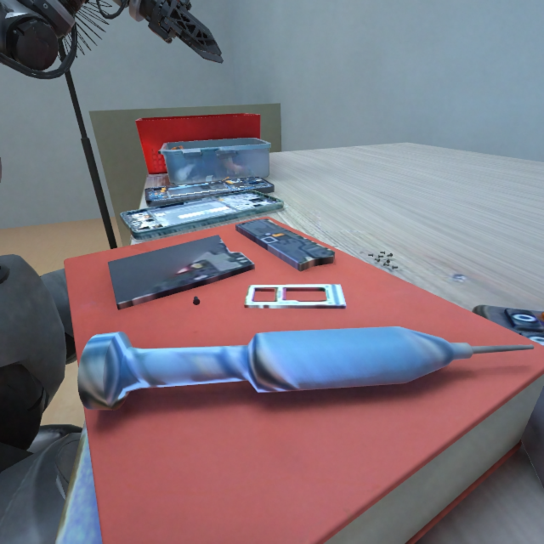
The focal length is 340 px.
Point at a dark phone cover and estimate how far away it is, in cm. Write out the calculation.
Position in the image: (126, 280)
Edges: (112, 286), (242, 253)
Span in the image = sqrt((242 - 112)^2 + (286 - 253)^2) = 134 px
Physical span ≈ 5.7 cm
Depth = focal length * physical span / span in the image = 340 * 5.7 / 134 = 14.5 cm
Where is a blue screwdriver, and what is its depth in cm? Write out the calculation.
Position in the image: (368, 358)
Edges: (78, 374), (446, 340)
Span in the image = sqrt((446 - 78)^2 + (374 - 340)^2) = 370 px
Physical span ≈ 8.5 cm
Depth = focal length * physical span / span in the image = 340 * 8.5 / 370 = 7.8 cm
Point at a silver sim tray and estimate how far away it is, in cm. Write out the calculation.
Position in the image: (332, 302)
Edges: (245, 296), (343, 296)
Span in the image = 343 - 245 = 98 px
Physical span ≈ 3.6 cm
Depth = focal length * physical span / span in the image = 340 * 3.6 / 98 = 12.5 cm
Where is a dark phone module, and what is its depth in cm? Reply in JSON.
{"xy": [306, 255], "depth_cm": 15.0}
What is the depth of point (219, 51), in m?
0.473
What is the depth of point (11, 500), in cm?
16.8
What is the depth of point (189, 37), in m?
0.459
